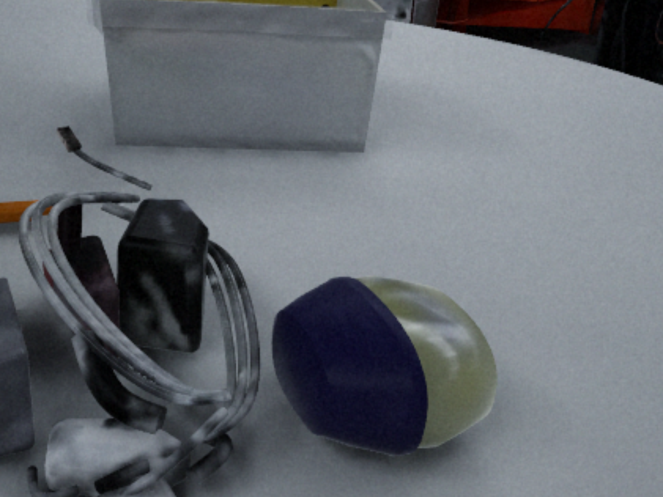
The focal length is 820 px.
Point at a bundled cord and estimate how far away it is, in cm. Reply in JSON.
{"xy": [159, 285], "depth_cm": 32.1}
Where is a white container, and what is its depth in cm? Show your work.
Location: (178, 73)
Opposite edges: (104, 42), (374, 83)
Apparent span = sqrt((374 - 104)^2 + (83 - 42)^2) = 273 px
Real span: about 18.4 cm
Distance = focal length * real span / apparent span = 820 * 18.4 / 273 = 55.3 cm
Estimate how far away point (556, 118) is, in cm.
71.2
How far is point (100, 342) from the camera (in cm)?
27.6
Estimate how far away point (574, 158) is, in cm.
61.3
